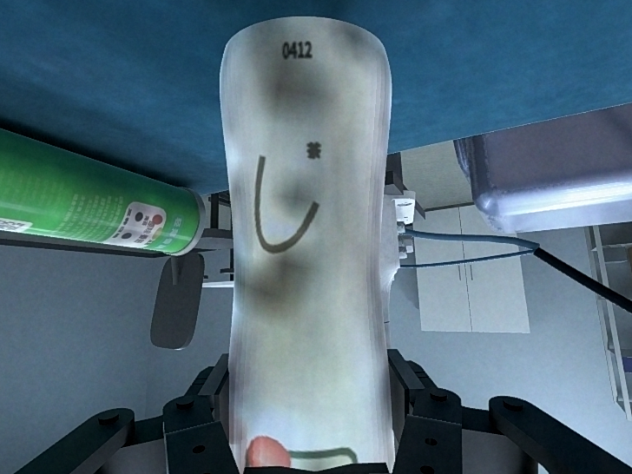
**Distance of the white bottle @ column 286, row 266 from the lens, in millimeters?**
Estimated at 108 mm.

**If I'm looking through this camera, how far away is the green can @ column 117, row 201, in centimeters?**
27.4 cm.

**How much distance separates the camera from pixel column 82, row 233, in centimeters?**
Somewhere near 26.8 cm.

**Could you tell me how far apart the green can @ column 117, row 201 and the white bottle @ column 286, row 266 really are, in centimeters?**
The distance is about 22.3 cm.

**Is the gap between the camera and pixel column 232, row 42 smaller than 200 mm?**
yep

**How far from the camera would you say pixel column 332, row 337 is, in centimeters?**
Maybe 10.9 cm.

